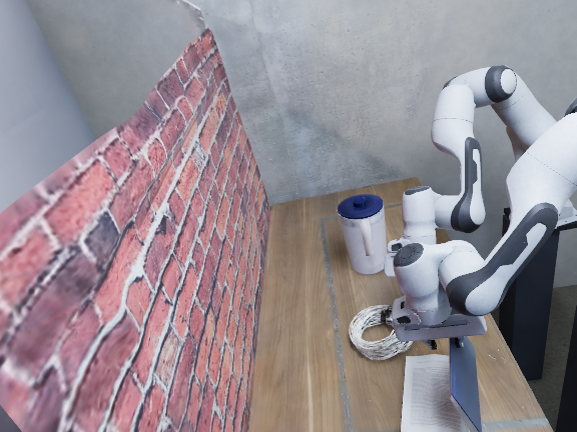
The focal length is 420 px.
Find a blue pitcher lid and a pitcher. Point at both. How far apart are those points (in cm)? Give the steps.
Blue pitcher lid: at (371, 202), depth ≈ 144.7 cm
Pitcher: at (370, 239), depth ≈ 139.1 cm
Gap in the image plane ≈ 12.5 cm
Depth gap = 144.7 − 139.1 = 5.6 cm
Total distance = √(gap in the image plane² + depth gap²) = √(12.5² + 5.6²) = 13.7 cm
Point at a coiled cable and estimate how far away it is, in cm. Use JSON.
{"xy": [373, 349], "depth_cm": 122.0}
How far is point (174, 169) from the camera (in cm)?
102.4
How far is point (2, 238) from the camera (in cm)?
46.7
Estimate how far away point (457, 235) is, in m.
2.218
